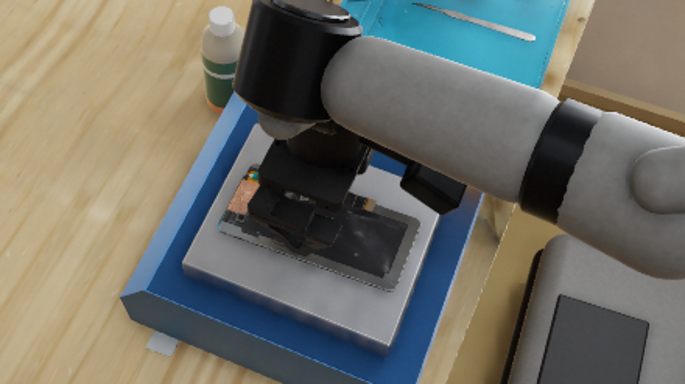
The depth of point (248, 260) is 32 in.
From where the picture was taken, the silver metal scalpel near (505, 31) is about 43 in away.
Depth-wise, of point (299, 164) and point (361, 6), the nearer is point (299, 164).
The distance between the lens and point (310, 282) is 31 in.
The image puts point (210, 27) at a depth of 37 in.
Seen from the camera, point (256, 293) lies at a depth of 31 in.
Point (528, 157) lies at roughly 19 in from the camera.
